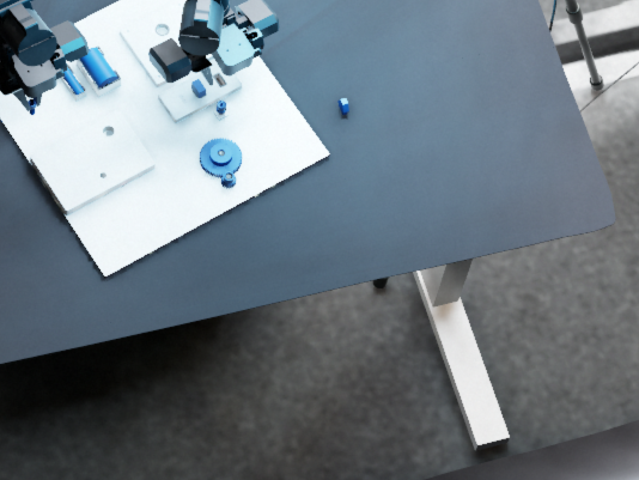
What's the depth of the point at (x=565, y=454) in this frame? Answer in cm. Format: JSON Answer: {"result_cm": 381}
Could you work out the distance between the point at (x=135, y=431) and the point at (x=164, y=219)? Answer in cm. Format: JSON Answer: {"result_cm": 87}
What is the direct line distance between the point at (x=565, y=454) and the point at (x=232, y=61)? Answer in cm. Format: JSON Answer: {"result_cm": 120}
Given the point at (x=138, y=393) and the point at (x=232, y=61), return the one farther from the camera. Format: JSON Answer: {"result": "point at (x=138, y=393)"}
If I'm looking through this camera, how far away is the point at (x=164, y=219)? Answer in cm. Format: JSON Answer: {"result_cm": 305}
